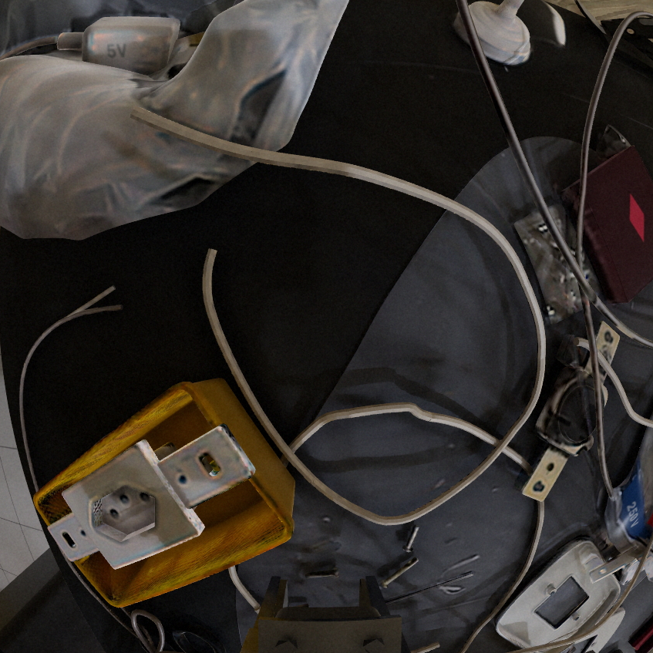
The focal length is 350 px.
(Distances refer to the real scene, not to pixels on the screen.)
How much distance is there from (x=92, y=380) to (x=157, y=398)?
7.4 cm

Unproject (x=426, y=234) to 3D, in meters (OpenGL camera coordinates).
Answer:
(0.045, 0.041, -0.148)

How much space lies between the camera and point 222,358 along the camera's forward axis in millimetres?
146

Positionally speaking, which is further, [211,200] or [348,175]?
[211,200]

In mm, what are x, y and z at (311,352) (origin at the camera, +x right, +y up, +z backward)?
(-7, -11, -147)

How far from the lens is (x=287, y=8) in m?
0.080

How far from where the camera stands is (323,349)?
0.483 feet

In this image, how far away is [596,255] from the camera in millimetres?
141

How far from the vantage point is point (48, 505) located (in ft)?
0.352

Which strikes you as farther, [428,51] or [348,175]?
[428,51]

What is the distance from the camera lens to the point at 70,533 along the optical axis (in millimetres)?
98

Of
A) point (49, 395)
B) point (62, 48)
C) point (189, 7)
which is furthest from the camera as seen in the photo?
point (49, 395)

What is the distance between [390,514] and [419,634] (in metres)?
0.103

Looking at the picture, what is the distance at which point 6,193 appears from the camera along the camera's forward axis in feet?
0.269

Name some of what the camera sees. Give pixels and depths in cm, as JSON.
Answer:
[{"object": "white charger", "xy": [116, 34], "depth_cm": 8.9}, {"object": "white socket", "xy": [163, 503], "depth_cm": 9.5}, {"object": "electrical component", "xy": [570, 407], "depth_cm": 13.3}, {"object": "white cord", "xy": [379, 177], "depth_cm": 9.5}, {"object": "dark red small box", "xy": [621, 243], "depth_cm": 13.1}]

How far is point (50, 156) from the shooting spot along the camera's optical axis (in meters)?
0.077

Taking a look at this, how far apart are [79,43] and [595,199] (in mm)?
254

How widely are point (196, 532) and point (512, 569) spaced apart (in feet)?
0.590
